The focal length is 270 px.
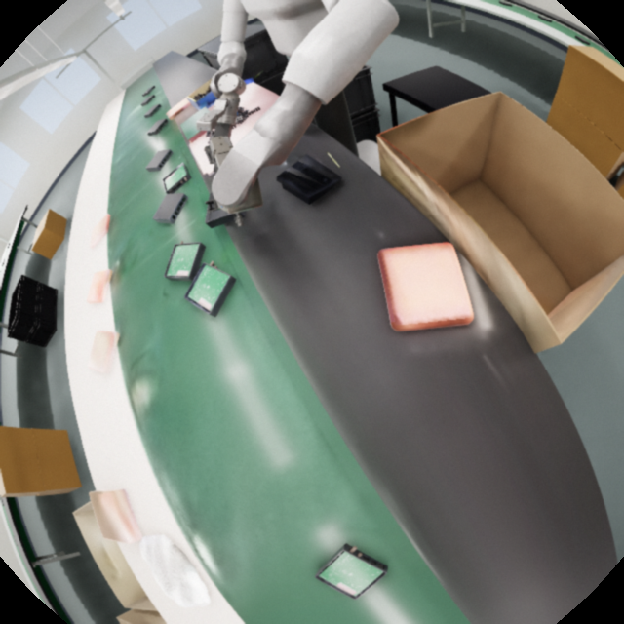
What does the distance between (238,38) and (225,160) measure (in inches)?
29.90

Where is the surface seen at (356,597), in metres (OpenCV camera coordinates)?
(0.095, 0.609, 0.348)

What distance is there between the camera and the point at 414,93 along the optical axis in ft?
3.32

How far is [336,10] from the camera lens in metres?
0.20

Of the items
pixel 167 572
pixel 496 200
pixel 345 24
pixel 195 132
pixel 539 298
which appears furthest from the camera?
pixel 195 132

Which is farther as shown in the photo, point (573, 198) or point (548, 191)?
point (548, 191)

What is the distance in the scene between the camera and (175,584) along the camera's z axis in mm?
433

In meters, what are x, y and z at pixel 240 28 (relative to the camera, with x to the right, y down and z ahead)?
(-0.236, -0.932, 0.526)

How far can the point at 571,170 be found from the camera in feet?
1.35

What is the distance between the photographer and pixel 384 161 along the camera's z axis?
56.4 cm

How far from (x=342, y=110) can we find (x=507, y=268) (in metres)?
0.76

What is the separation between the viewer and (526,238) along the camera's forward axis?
0.73m

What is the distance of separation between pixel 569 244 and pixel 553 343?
540mm

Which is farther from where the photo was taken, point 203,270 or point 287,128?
point 203,270

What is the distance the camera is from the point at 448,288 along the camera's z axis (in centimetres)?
45.0

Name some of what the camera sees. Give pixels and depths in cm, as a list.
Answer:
- rounded square slab (418, 292): 46.5 cm
- board (352, 574): 37.1 cm

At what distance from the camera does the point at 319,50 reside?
8.92 inches

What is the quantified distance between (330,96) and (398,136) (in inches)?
12.69
